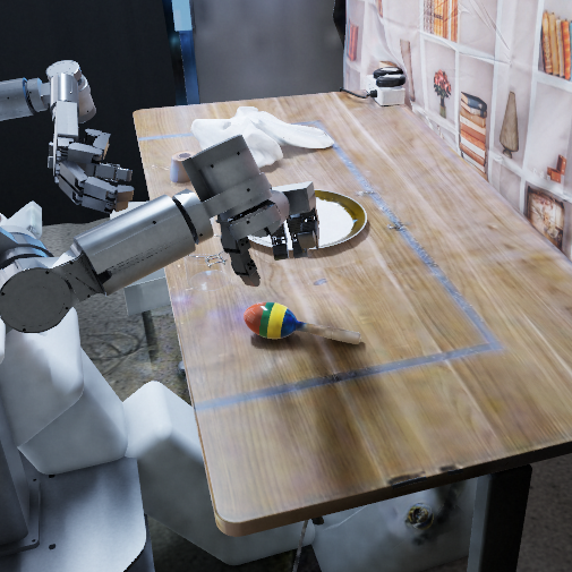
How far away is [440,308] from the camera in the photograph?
1.348 metres

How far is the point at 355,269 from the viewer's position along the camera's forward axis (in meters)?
1.470

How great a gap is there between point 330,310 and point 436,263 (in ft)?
0.821

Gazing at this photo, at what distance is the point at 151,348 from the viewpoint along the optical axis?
9.074ft

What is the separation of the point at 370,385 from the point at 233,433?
214mm

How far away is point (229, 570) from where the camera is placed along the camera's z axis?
1.983m

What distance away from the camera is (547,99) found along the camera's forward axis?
1477 millimetres

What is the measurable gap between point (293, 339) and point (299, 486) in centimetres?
31.6

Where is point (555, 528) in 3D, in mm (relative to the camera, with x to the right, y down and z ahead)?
(695, 625, 2010)

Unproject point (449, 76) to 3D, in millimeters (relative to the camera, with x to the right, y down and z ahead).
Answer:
(387, -496, 1857)

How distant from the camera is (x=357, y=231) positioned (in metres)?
1.556

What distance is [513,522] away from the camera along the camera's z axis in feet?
3.755

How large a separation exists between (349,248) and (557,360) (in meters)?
0.480

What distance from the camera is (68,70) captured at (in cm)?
160.7

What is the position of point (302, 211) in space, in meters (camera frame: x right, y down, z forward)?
(0.026, -0.103, 1.107)

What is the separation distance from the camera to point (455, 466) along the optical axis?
103.9cm
